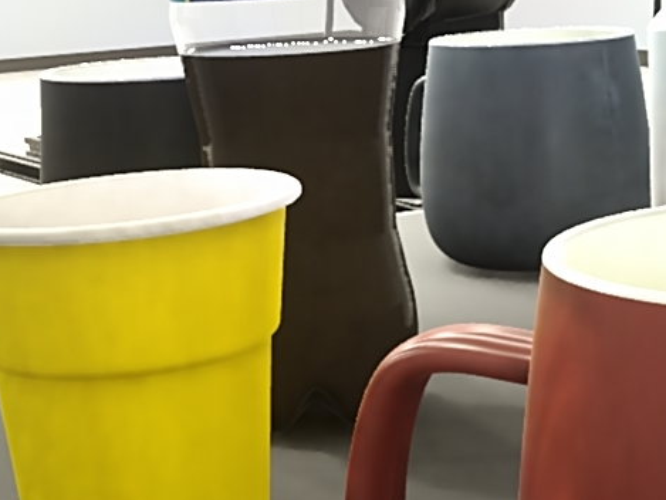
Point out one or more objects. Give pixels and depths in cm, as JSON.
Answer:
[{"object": "yellow cup", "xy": [156, 374], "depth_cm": 32.2}]

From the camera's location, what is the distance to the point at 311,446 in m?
0.44

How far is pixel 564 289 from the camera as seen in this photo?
218 millimetres

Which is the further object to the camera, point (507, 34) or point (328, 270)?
point (507, 34)

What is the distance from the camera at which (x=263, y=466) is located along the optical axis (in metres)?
0.35

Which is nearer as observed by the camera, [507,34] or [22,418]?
[22,418]

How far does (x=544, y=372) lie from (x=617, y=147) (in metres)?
0.41

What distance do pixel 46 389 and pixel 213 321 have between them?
0.115 ft

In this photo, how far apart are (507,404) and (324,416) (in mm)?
52

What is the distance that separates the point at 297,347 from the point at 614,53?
9.47 inches

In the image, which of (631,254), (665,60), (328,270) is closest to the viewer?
(631,254)

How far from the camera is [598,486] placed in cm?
21.0

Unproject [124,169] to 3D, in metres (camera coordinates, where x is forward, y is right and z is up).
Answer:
(0.526, -0.065, 0.025)

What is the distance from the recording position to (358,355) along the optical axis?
443 mm

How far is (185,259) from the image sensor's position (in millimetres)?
316

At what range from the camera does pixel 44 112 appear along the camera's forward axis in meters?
0.55

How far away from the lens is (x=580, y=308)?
214mm

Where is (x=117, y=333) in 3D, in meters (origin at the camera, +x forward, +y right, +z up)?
(0.317, -0.041, -0.016)
